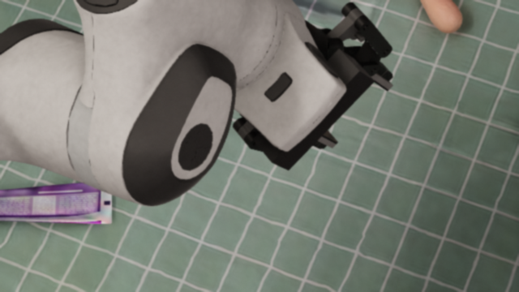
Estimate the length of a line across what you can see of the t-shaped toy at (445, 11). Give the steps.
Actual size ≈ 3.2 cm
Edge pixels: (430, 19), (457, 6)
Size in pixels = sqrt((457 - 430)^2 + (19 - 6)^2) = 30 px
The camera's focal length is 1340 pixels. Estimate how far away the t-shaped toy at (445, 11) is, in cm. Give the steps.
Depth = focal length * actual size / size in pixels = 1340 * 3.2 / 30 = 142.9 cm
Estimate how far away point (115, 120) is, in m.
0.837
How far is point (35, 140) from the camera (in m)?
0.883
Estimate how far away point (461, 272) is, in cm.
137.0
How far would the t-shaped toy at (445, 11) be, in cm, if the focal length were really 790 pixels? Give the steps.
Depth = focal length * actual size / size in pixels = 790 * 3.2 / 30 = 84.3 cm
